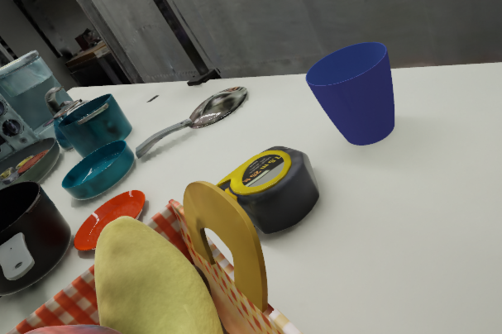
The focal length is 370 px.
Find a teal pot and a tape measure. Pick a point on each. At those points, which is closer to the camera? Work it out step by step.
Teal pot: at (88, 123), depth ≈ 67.1 cm
Tape measure: at (270, 200), depth ≈ 30.0 cm
Depths: 30.0 < 67.1
Closer: tape measure
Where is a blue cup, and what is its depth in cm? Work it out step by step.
Pixel: (341, 78)
Opposite edges: (338, 49), (383, 138)
Span in the image = √((383 - 338)² + (138 - 49)²) = 100 px
Actual span ≈ 10.1 cm
Distance = focal length × actual span / span in the image = 370 × 10.1 / 100 = 37.4 cm
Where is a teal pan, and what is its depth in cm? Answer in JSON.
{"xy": [99, 176], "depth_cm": 53.7}
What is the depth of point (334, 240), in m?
0.29
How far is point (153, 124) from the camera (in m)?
0.72
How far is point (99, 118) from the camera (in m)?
0.68
